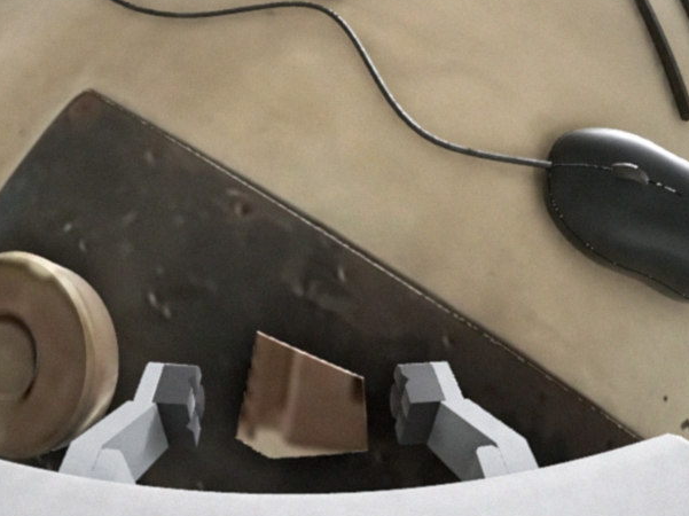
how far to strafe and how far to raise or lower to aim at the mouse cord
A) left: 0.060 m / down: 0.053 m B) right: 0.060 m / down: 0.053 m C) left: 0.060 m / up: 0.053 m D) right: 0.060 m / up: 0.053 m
D
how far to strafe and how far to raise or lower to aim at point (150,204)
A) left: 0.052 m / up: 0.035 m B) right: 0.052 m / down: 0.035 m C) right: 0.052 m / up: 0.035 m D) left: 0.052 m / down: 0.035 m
A
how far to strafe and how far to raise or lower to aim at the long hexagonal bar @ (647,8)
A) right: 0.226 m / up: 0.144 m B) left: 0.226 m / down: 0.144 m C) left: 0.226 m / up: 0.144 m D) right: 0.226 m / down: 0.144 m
A
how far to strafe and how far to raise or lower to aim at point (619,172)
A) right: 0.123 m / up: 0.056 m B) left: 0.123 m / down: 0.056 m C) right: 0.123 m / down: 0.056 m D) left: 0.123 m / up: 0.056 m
A
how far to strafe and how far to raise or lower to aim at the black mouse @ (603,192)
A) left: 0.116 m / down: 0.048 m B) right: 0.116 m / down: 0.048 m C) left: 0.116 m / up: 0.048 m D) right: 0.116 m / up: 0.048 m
D
